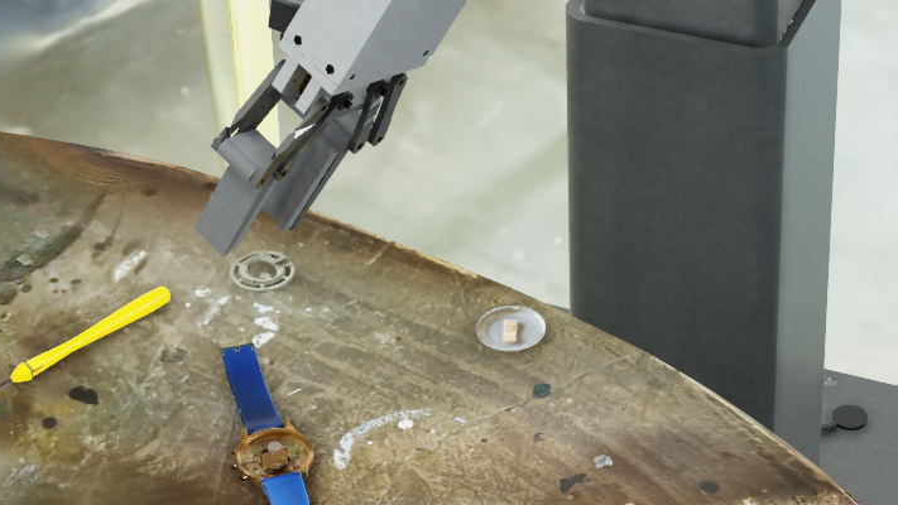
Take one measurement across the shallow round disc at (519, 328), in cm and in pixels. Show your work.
Actual span ≈ 3.6 cm
Edge pixels: (476, 328), (545, 328)
Span in pixels = 545 - 476 = 69 px
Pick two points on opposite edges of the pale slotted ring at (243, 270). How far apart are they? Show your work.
Actual span ≈ 3.6 cm
Edge pixels: (228, 271), (295, 271)
Span in pixels = 295 - 228 = 67 px
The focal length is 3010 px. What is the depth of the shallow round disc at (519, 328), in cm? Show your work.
Distance from the camera = focal length * actual span / span in pixels = 3010 * 3.6 / 69 = 157.0 cm
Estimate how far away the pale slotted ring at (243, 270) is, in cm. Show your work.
Distance from the camera = focal length * actual span / span in pixels = 3010 * 3.6 / 67 = 161.7 cm
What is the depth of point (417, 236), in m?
3.335
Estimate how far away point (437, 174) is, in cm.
342.9
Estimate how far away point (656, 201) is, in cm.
187.4
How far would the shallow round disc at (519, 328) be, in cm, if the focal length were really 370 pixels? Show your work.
Distance from the camera = focal length * actual span / span in pixels = 370 * 3.6 / 69 = 19.3 cm
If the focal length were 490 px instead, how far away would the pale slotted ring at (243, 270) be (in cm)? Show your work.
Distance from the camera = focal length * actual span / span in pixels = 490 * 3.6 / 67 = 26.3 cm
